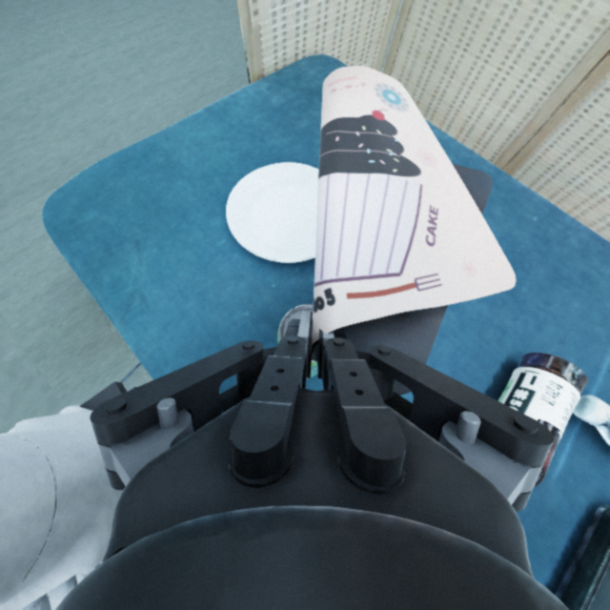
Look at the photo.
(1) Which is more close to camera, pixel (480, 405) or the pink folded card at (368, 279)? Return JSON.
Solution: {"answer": "pixel (480, 405)"}
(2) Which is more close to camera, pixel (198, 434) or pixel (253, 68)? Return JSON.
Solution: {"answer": "pixel (198, 434)"}
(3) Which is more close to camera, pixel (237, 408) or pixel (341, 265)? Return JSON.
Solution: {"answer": "pixel (237, 408)"}
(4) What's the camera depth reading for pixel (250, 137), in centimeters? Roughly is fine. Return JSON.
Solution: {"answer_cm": 52}
